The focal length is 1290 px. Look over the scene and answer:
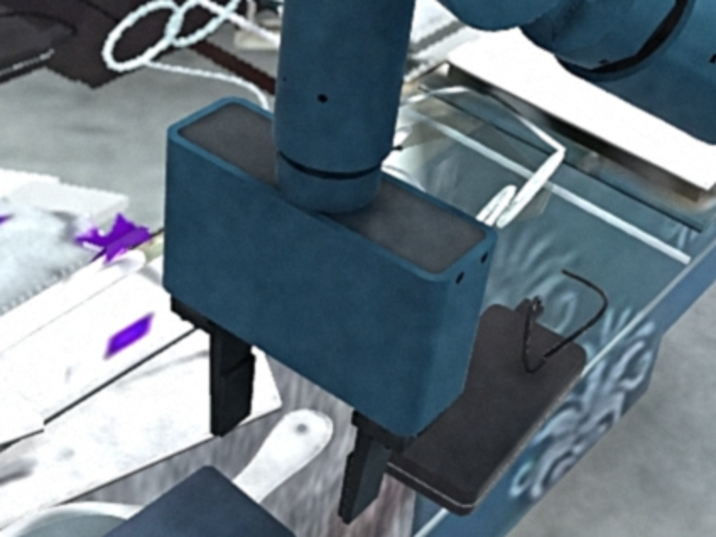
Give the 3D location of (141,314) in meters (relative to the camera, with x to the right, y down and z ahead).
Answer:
(-0.121, 0.026, 0.716)

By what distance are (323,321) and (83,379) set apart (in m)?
0.20

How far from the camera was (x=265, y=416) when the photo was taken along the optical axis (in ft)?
2.27

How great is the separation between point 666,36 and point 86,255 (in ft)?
1.31

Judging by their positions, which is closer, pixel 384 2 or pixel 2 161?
pixel 384 2

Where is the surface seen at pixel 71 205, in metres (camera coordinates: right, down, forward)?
(-0.158, -0.035, 0.712)

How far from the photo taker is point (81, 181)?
70.9 centimetres

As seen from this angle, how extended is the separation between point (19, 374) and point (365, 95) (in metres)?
0.30

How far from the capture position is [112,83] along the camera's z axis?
0.69 meters

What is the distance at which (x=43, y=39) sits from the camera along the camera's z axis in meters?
0.63

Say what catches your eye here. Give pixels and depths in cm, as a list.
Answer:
- white flat strip (56,299): 70.8 cm

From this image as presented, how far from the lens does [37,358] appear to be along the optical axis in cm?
68.2

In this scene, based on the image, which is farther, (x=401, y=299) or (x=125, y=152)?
(x=125, y=152)

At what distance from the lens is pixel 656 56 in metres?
0.46

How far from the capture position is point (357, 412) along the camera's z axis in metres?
0.55

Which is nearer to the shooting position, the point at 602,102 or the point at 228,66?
the point at 228,66

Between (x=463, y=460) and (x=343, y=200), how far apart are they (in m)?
0.21

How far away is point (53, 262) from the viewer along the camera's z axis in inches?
28.49
